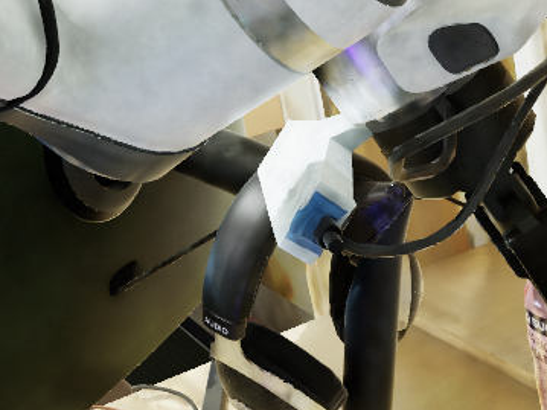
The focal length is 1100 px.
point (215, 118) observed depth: 18 inches.
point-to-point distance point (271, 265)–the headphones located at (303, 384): 58 inches.
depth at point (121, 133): 18 inches.
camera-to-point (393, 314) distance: 31 inches.
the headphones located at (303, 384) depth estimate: 30 inches.
